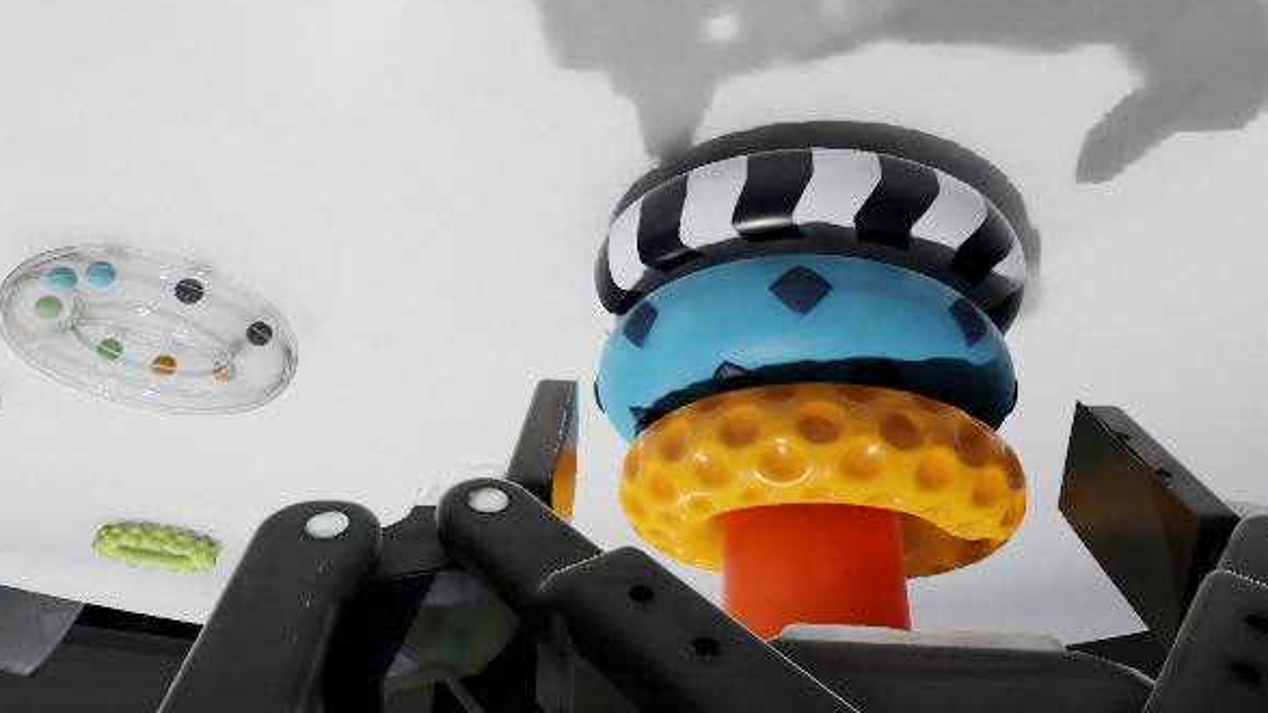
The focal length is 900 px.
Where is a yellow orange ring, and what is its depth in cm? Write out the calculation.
Position in the image: (787, 426)
Opposite edges: (620, 472), (1027, 486)
Span in pixels = √((1027 - 620)² + (486 - 472)²) = 407 px
Actual span ≈ 8.3 cm
Distance from the camera = focal length · actual span / span in pixels = 900 · 8.3 / 407 = 18.4 cm
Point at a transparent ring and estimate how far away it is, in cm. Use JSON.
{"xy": [42, 303], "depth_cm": 24.3}
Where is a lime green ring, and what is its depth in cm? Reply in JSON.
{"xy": [117, 536], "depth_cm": 50.5}
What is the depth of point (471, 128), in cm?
20.3
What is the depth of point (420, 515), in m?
0.118
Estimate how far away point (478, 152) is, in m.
0.210
